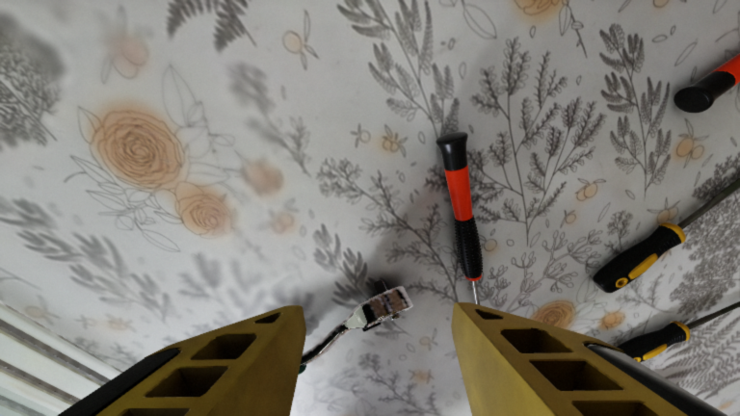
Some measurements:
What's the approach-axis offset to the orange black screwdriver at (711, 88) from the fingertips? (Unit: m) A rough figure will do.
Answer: ~0.08m.
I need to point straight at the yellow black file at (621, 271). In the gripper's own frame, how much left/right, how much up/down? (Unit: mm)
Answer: Right 165mm, then down 38mm.
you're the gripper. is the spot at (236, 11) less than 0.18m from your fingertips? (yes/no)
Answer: Yes.
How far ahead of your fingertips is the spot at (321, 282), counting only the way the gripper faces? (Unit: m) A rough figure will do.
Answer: ~0.07m.
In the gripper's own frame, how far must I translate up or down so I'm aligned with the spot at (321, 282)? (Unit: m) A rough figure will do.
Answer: Down 0.04m.
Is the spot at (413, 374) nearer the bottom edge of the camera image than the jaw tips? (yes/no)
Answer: Yes.
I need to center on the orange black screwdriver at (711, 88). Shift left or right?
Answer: Right.
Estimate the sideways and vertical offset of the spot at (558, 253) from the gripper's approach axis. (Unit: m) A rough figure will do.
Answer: Right 0.13m, then down 0.03m.
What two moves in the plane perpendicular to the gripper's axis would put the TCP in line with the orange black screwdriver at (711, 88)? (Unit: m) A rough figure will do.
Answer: Right 0.17m, then up 0.07m.
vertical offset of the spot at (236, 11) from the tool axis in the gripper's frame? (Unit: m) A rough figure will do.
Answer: Up 0.10m.
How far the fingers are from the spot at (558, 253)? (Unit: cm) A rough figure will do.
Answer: ~16cm.
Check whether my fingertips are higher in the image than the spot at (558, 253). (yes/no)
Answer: No.
